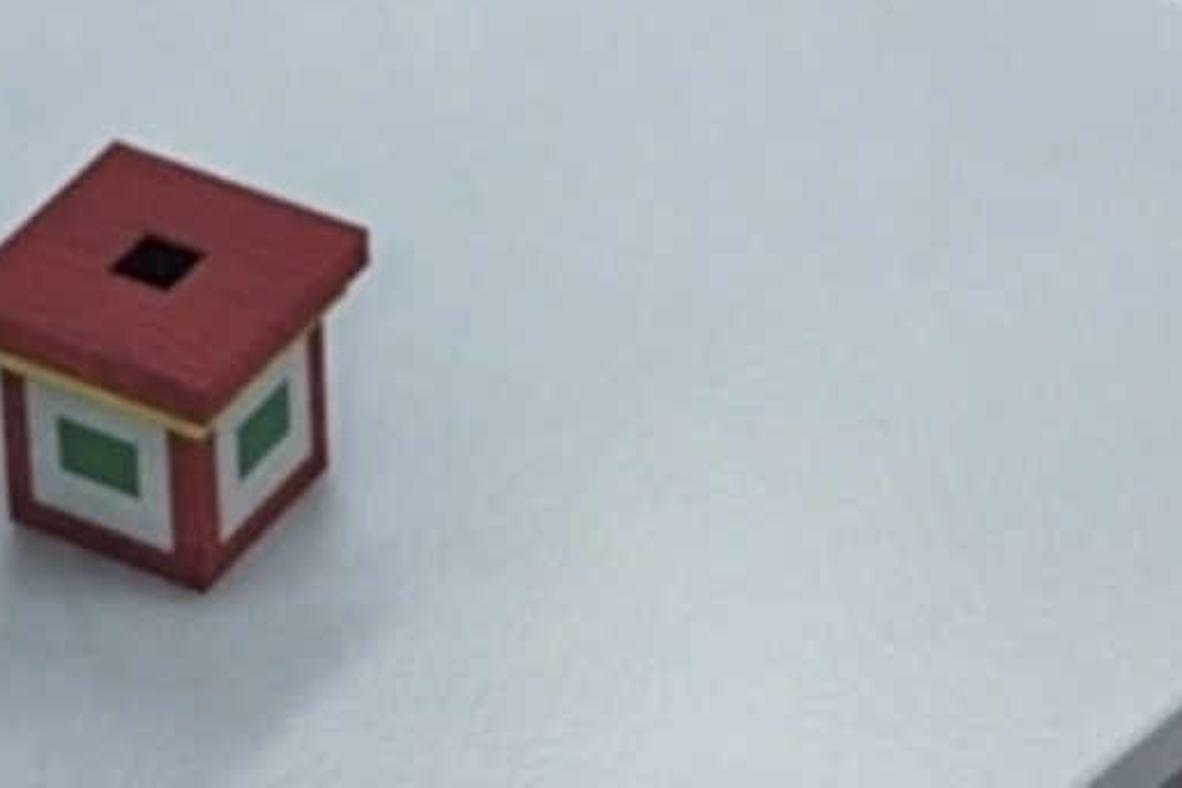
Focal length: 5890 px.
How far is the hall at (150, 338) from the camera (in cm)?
134.5
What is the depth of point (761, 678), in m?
1.31
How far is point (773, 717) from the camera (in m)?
1.30
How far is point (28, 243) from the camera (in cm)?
133.3
